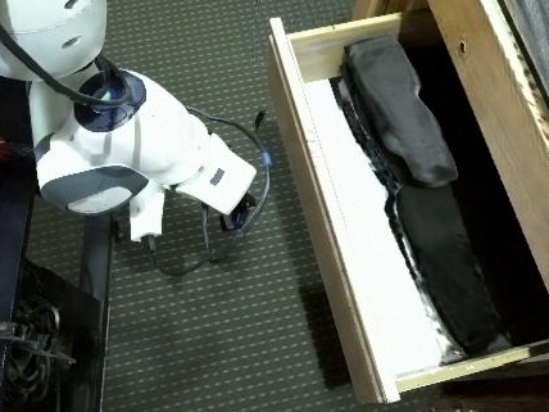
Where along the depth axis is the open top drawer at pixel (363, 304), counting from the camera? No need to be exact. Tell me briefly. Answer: About 0.7 meters.
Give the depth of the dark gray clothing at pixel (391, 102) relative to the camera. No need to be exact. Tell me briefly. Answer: The camera is 0.9 meters from the dark gray clothing at pixel (391, 102).
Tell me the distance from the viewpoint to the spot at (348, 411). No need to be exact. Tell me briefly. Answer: 1.3 meters or so.
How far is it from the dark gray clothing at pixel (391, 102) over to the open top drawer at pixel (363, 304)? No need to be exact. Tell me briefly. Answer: Close to 0.4 meters.
